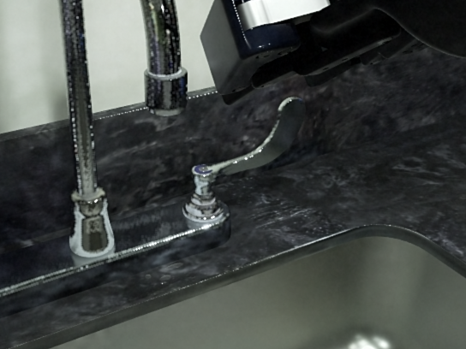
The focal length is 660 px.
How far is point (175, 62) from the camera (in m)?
0.334
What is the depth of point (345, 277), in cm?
61.3
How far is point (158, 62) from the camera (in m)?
0.332
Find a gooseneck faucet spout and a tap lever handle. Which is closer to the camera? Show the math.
Gooseneck faucet spout: pixel (166, 68), depth ≈ 33.4 cm
Tap lever handle: pixel (288, 129), depth ≈ 57.8 cm
Depths: 33.4 < 57.8
Answer: gooseneck faucet spout
